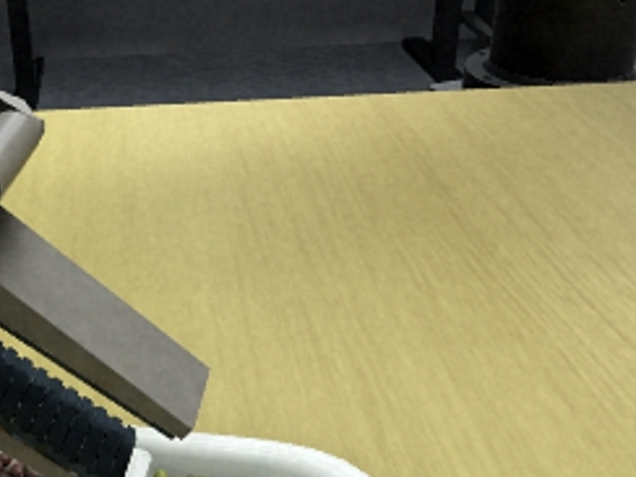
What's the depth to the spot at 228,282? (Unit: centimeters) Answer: 40.3
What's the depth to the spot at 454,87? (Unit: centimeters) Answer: 79.4
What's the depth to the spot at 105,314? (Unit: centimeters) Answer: 19.2
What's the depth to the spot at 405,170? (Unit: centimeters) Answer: 51.7
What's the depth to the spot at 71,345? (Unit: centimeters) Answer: 18.0
